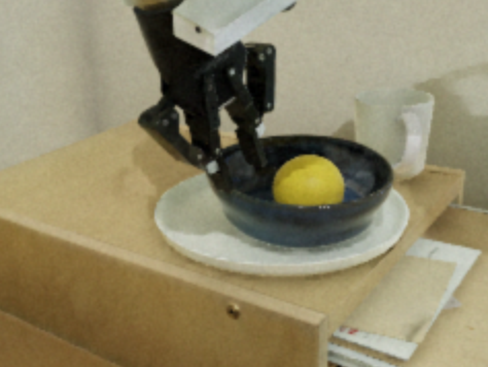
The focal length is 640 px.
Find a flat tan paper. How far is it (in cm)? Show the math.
Location: (421, 291)
Edges: (377, 284), (436, 311)
Size in the image = √((436 - 377)² + (311 - 284)²) = 65 px
Real size ≈ 6.2 cm
Distance from the camera = focal length × real size / size in the image = 640 × 6.2 / 65 = 61.0 cm
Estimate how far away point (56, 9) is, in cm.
118.0
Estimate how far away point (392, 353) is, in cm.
51.6
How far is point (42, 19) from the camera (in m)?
1.16
